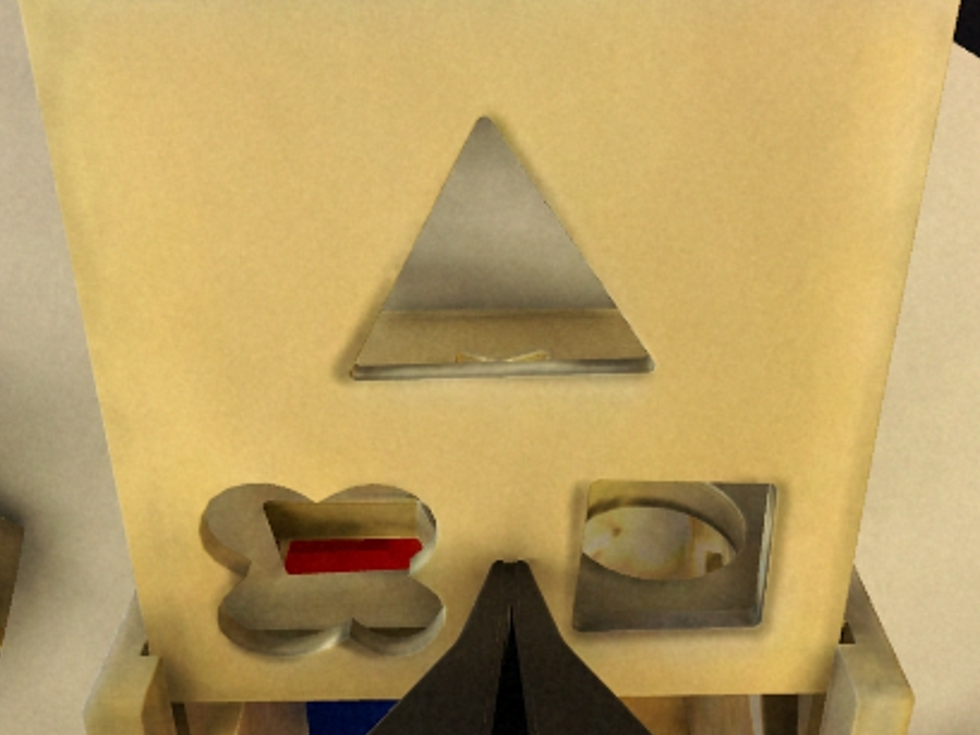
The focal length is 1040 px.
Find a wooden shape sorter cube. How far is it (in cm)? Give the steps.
Pixel: (710, 183)
Edges: (93, 373), (888, 373)
Span in pixels = 888 - 93 = 795 px
Real span ~ 12.2 cm
Distance from the camera = focal length * real span / span in pixels = 1040 * 12.2 / 795 = 16.0 cm
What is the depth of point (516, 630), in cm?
15.1
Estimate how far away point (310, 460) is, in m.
0.17
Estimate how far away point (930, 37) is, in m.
0.14
